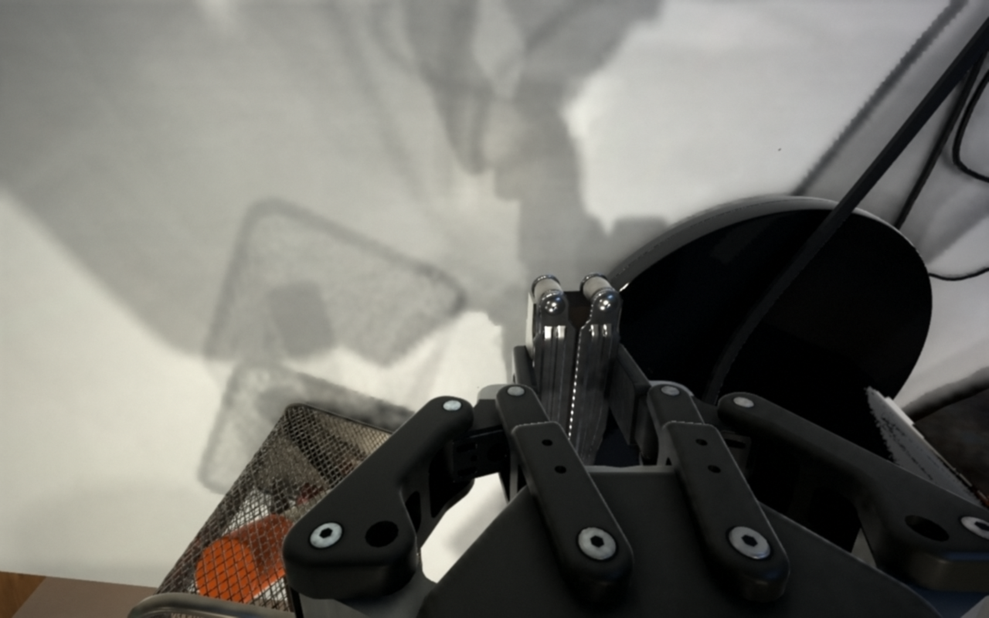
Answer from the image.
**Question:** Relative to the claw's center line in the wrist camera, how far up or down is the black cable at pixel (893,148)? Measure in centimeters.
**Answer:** up by 8.2 cm

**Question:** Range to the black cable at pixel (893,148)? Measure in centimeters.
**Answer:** 16.0 cm

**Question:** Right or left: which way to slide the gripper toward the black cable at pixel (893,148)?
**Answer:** right

